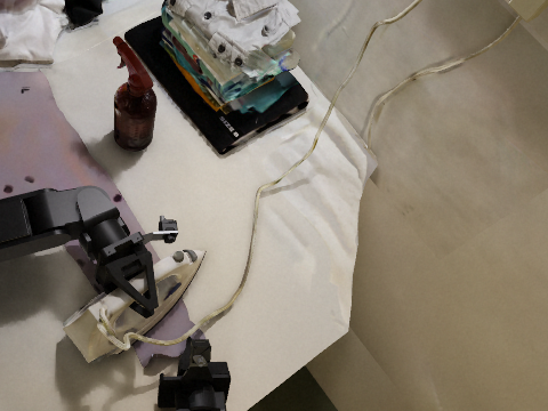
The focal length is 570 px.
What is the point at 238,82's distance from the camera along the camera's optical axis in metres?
1.008

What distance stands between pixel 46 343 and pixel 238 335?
0.981 feet

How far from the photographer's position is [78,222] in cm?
80.4

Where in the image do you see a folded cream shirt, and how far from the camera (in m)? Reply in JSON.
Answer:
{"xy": [188, 35], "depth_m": 1.005}

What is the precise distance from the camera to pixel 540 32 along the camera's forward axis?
0.761 m

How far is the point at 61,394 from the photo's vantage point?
2.727 ft

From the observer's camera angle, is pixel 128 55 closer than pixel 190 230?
Yes

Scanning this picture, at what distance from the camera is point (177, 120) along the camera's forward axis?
108.6cm

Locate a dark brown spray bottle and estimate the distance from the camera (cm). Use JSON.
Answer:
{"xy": [131, 109], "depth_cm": 92.1}

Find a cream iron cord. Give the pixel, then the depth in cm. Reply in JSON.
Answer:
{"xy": [104, 329], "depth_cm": 74.5}

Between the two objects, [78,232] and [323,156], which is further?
[323,156]

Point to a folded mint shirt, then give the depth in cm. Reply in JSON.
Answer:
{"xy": [283, 59], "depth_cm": 103.5}

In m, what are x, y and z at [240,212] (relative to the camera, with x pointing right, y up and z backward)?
(-0.061, -0.013, -1.036)

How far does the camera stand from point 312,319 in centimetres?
98.5

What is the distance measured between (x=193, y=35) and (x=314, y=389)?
1164 mm

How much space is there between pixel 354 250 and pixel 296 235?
0.113 metres

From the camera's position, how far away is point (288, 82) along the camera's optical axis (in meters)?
1.147

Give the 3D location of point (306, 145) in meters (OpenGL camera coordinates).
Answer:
(0.064, 0.118, -1.135)

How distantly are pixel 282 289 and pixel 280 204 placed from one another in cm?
16.2

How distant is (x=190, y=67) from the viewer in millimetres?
1068

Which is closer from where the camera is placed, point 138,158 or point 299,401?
point 138,158
